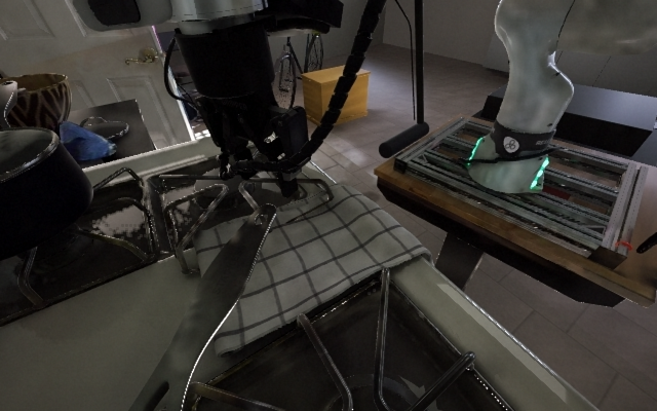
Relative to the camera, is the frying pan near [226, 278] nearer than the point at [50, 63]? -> Yes.
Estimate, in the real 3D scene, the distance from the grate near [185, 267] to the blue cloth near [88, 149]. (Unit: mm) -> 837 mm.
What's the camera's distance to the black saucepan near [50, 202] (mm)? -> 293 mm.
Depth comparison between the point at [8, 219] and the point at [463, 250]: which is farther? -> The point at [463, 250].
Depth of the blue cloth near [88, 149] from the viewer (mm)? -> 836 mm.
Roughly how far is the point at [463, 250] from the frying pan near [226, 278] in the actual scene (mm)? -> 700 mm.
